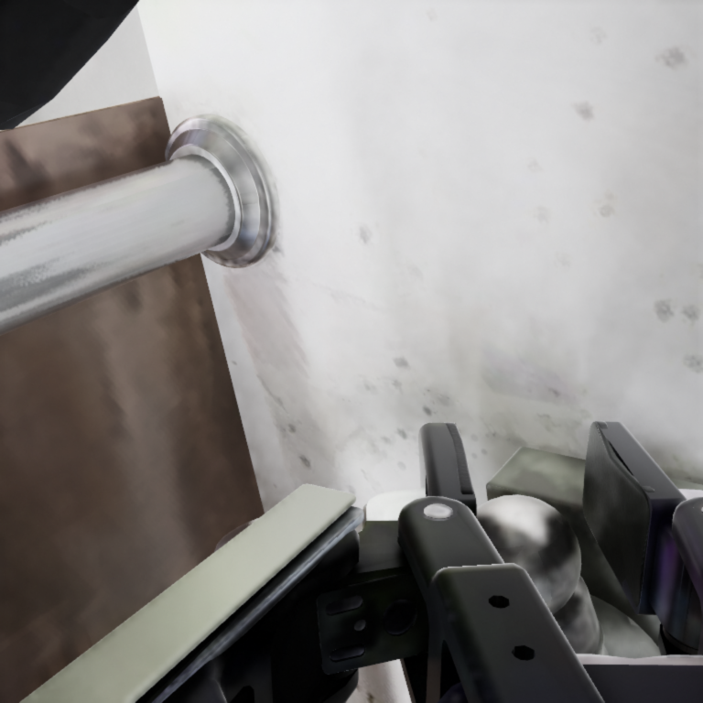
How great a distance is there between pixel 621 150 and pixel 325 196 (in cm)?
8.1

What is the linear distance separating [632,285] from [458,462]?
0.056m

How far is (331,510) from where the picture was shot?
114 millimetres

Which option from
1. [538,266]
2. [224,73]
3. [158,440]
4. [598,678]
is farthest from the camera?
[158,440]

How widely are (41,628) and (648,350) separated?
7.15 inches

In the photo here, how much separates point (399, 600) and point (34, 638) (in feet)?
0.504

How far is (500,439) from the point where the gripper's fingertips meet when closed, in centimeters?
3.8

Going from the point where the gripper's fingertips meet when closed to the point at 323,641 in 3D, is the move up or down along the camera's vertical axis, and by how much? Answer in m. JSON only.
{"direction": "down", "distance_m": 0.019}

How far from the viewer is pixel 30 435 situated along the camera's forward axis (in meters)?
0.218

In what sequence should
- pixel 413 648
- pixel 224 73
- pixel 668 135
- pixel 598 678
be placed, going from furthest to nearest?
1. pixel 224 73
2. pixel 668 135
3. pixel 413 648
4. pixel 598 678

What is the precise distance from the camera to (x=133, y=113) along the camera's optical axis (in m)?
0.230

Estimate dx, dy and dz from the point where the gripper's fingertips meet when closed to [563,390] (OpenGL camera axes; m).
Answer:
(0.014, 0.014, -0.019)

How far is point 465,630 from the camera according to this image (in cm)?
8.7

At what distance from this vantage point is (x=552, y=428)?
0.194 meters

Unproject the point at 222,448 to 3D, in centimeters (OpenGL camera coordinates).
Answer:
(-4.4, -3.3, -27.3)

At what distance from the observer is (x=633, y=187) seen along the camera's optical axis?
0.157 m

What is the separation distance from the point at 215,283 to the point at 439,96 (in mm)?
107

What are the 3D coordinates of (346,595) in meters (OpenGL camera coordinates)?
(-0.001, -0.035, -0.113)

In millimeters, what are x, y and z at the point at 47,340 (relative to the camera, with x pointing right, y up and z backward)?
(-84, 3, -218)

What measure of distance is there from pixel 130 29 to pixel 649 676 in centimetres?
116.4

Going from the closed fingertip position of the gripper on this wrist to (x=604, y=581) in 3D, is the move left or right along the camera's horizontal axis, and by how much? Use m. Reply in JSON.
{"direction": "right", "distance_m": 0.021}

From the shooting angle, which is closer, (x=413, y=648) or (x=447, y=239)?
(x=413, y=648)

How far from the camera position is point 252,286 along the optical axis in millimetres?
245

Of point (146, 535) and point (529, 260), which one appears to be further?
point (146, 535)

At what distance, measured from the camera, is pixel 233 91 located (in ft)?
0.712

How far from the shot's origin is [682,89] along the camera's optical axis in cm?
14.5

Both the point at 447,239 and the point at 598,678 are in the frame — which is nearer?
the point at 598,678
